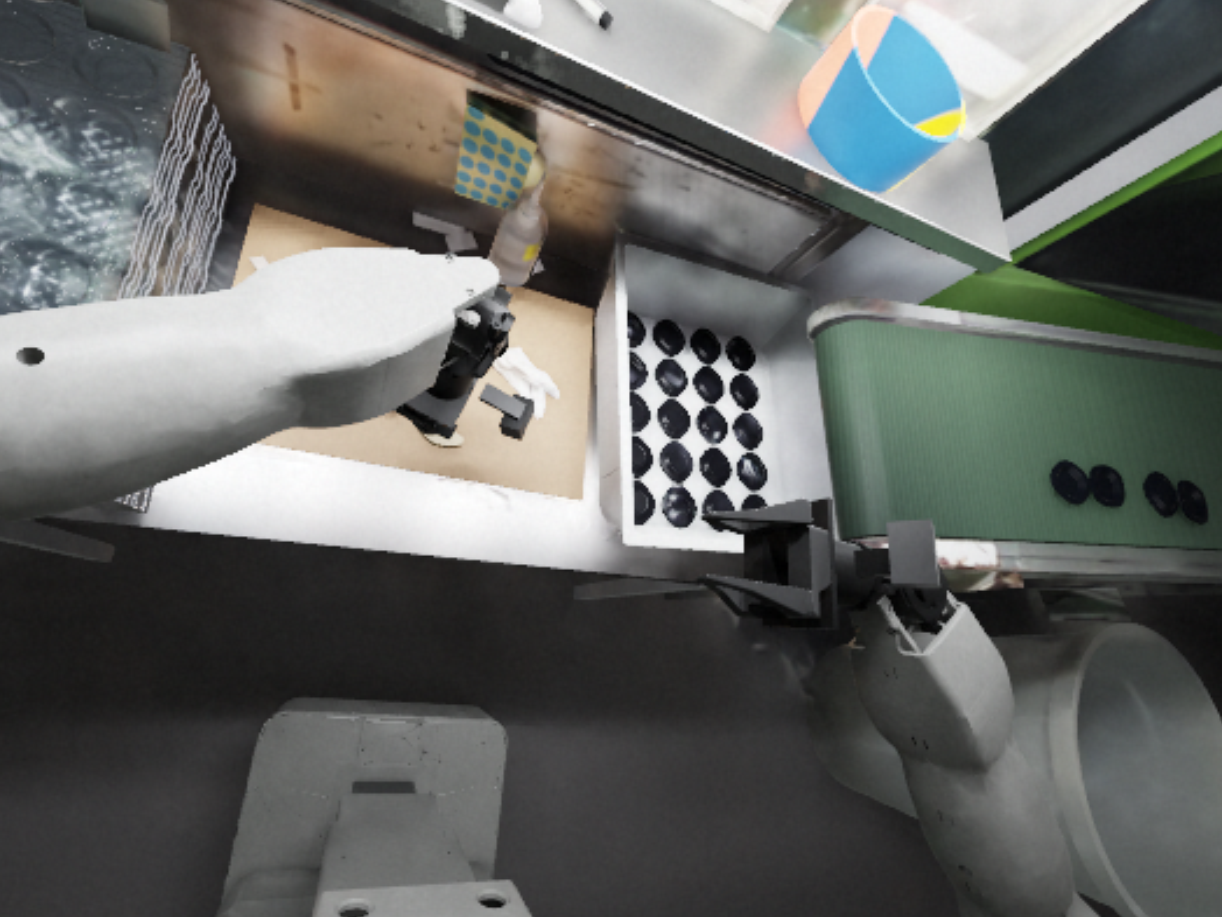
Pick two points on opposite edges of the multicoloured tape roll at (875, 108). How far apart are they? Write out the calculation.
Physical size ≈ 13.4 cm
Opposite edges: (827, 50), (933, 156)
Size in pixels = √((933 - 827)² + (156 - 50)²) = 150 px
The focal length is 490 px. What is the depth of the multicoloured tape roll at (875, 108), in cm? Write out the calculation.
Distance from the camera = focal length × physical size / size in pixels = 490 × 13.4 / 150 = 43.8 cm
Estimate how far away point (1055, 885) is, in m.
0.42
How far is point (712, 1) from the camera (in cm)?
45.1
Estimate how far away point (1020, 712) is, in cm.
111.1
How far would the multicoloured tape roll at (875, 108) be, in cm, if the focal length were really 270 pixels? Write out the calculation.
Distance from the camera = focal length × physical size / size in pixels = 270 × 13.4 / 150 = 24.1 cm
